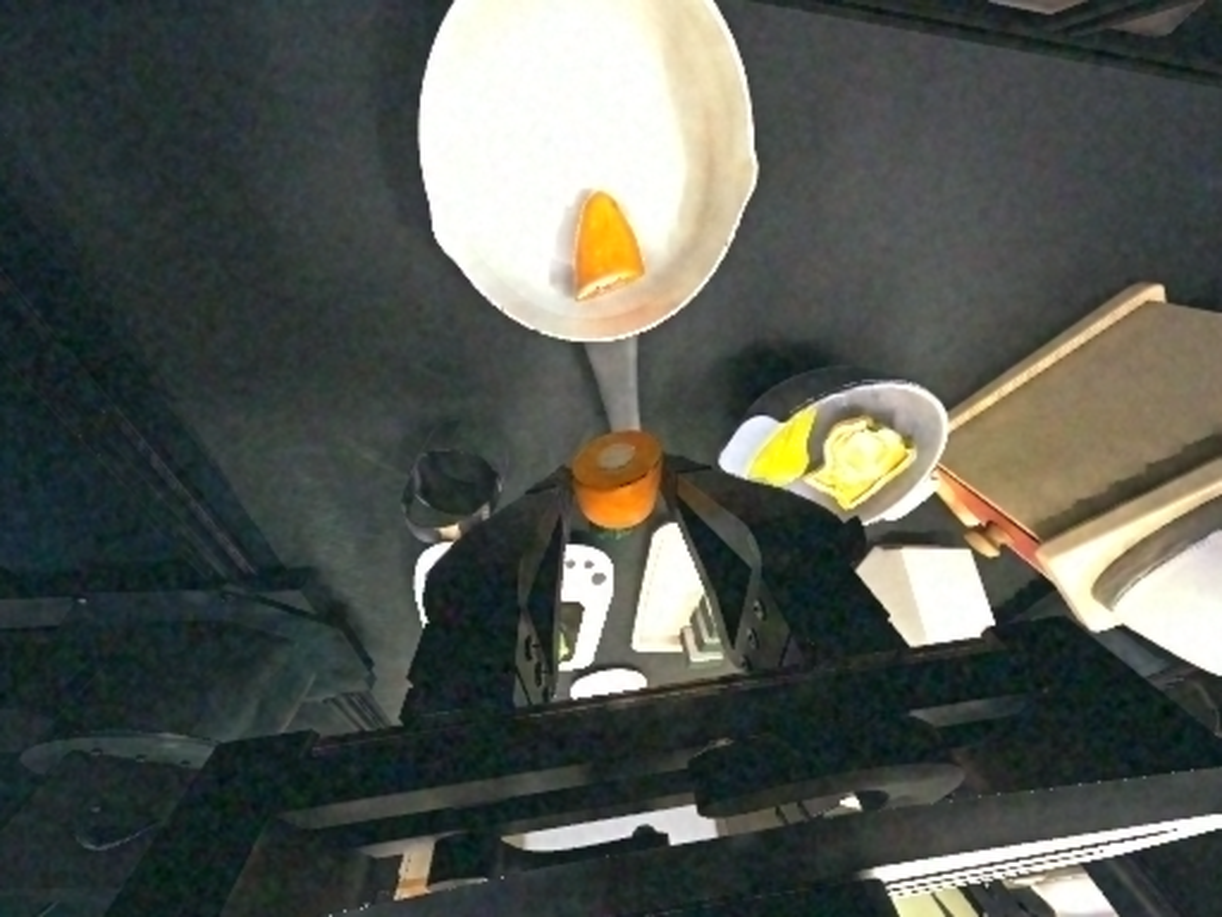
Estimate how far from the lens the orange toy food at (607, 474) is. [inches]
Approximately 5.1 in.
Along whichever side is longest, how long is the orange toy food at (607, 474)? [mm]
close to 46 mm
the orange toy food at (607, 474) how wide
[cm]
Best guess: 3.1 cm.
